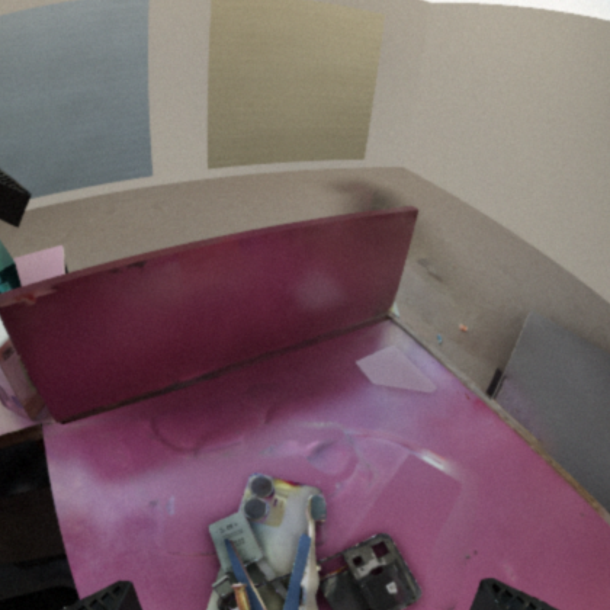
In three-dimensional space, how far apart are the point at column 340, row 352 and the point at column 238, row 491? Give it in cm. Use a full sentence.
Measured point to point, the point at column 340, row 352 and the point at column 238, row 491 are 23.7 cm apart.
Compare the point at column 276, row 609 with the point at column 516, row 392: which one is closer to the camera? Use a full sentence.
Comparing how far the point at column 276, row 609 and the point at column 516, row 392 are from the camera, the nearer is the point at column 276, row 609.
What depth does the camera see the point at column 369, row 286 at? Give it in cm. Use a full sentence.
In this image, the depth of the point at column 369, row 286 is roughly 52.4 cm.
Which of the point at column 603, row 436 or the point at column 466, row 330 is the shorter distance from the camera? Use a full sentence.
Looking at the point at column 603, row 436 and the point at column 466, row 330, the camera sits closer to the point at column 603, row 436.
What's the distance between the point at column 516, row 392 and the point at column 369, row 286? Give it in cm. Use a full sentence.
In the real scene, the point at column 516, row 392 and the point at column 369, row 286 are separated by 134.6 cm, point to point.
camera to the point at column 238, row 491 distance pls
Give it in cm. Use a full sentence.
The z-distance from the camera to the point at column 238, row 491 is 34.3 cm.
What is the depth value of the point at column 340, row 352? Give it in cm. Use a full sentence.
In this image, the depth of the point at column 340, row 352 is roughly 51.4 cm.
